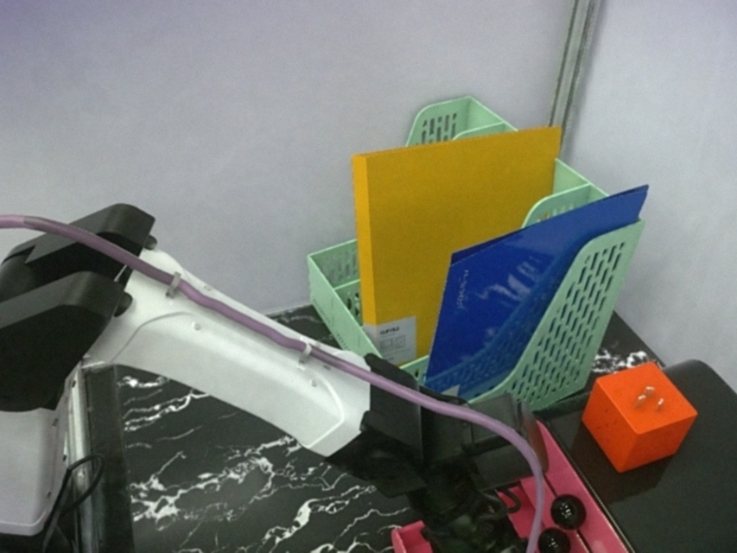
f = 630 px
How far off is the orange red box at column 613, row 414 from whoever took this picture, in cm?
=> 51.8
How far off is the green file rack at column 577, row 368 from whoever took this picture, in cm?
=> 78.4
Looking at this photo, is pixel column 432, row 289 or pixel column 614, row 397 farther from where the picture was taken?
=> pixel column 432, row 289
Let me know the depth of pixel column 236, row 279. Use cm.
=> 92.1
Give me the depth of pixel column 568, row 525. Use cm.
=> 52.5
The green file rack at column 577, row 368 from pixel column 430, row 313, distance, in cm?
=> 19.7
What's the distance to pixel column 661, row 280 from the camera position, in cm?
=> 84.7
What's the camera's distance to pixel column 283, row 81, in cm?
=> 75.5
